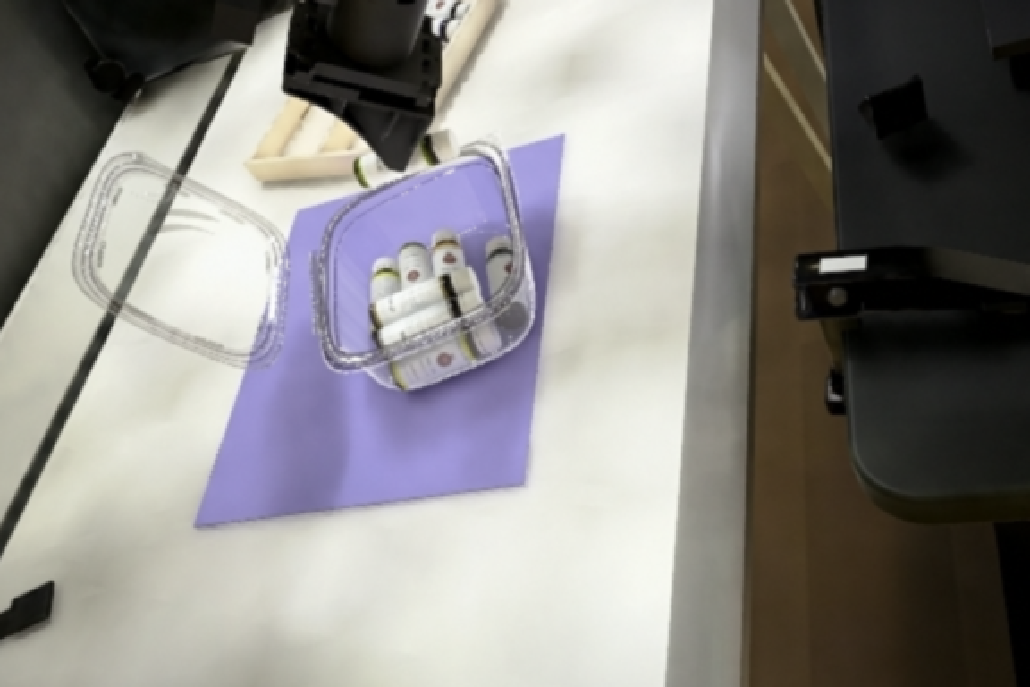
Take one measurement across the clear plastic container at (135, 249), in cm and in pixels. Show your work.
Physical size ≈ 14.8 cm
Edge pixels: (85, 212), (285, 312)
Apparent size = √((285 − 85)² + (312 − 212)²) = 224 px
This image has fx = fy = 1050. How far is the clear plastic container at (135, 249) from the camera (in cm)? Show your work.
Depth = focal length × physical size ÷ apparent size = 1050 × 14.8 ÷ 224 = 69.4 cm
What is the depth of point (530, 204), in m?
0.80
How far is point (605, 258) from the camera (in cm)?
73.0
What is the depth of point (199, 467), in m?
0.79
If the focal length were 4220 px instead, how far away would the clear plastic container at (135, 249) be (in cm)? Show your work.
Depth = focal length × physical size ÷ apparent size = 4220 × 14.8 ÷ 224 = 278.8 cm
